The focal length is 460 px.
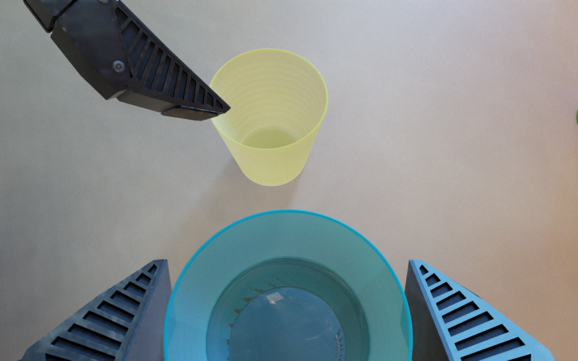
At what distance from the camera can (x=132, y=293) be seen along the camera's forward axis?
0.13 meters

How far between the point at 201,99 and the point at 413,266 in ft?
0.40

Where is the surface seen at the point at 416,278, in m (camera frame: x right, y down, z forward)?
(0.038, 0.029, 0.137)

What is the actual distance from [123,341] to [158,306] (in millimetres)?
21

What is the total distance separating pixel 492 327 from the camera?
0.391 ft

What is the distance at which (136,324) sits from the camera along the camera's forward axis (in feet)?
0.39

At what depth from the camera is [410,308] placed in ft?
0.47

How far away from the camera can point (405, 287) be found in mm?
149

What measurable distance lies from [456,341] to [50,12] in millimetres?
180

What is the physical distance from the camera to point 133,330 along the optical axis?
0.12 meters

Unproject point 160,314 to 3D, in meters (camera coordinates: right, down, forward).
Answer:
(-0.039, 0.041, 0.138)

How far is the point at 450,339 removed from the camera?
0.12 meters

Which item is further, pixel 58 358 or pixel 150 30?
pixel 150 30

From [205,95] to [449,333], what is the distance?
0.14 metres

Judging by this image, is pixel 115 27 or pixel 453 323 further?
pixel 115 27

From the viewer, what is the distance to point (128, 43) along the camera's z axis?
7.54 inches
